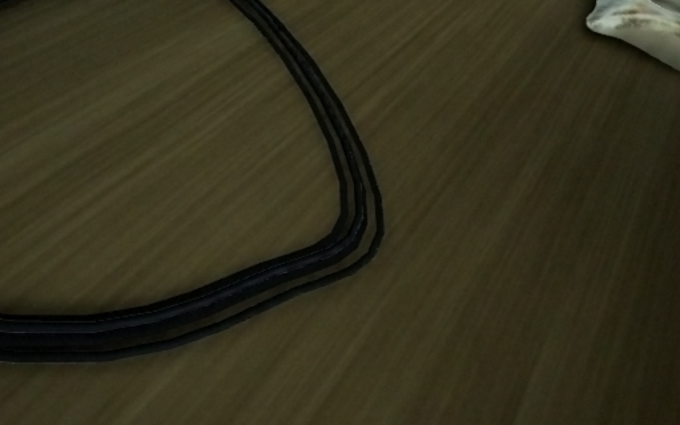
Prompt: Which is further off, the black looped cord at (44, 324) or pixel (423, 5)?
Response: pixel (423, 5)

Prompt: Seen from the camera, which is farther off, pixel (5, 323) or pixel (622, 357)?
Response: pixel (622, 357)

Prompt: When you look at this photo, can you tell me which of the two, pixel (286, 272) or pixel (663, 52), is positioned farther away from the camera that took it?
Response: pixel (663, 52)

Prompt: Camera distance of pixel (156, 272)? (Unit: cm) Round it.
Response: 12

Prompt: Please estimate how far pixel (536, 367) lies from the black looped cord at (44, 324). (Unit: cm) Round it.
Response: 17

